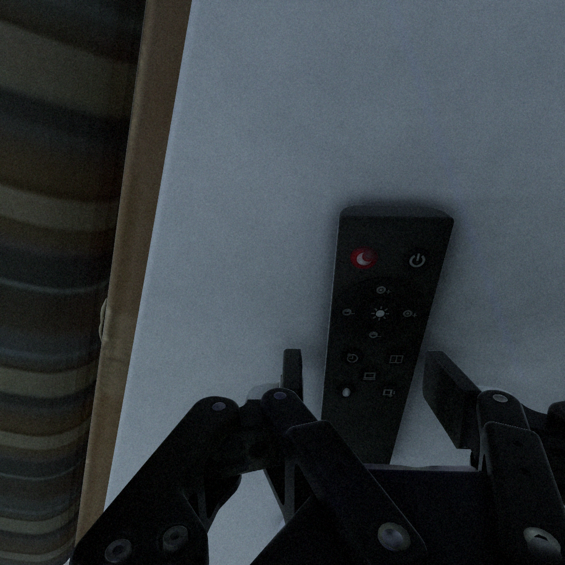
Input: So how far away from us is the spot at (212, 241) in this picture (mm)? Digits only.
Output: 147
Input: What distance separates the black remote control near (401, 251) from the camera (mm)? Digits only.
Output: 131
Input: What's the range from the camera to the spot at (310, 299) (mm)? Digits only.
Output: 161
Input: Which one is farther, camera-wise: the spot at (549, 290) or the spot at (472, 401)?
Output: spot at (549, 290)
